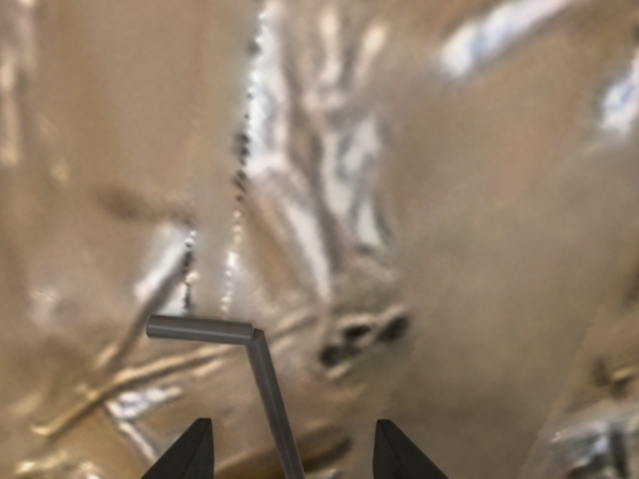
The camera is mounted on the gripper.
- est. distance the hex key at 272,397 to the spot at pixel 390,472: 1 inch
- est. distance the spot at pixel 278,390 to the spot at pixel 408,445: 1 inch
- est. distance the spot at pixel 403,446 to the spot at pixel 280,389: 1 inch
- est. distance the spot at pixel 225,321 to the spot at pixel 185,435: 1 inch
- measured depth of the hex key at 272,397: 4 inches
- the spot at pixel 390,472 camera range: 4 inches
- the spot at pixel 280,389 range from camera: 4 inches
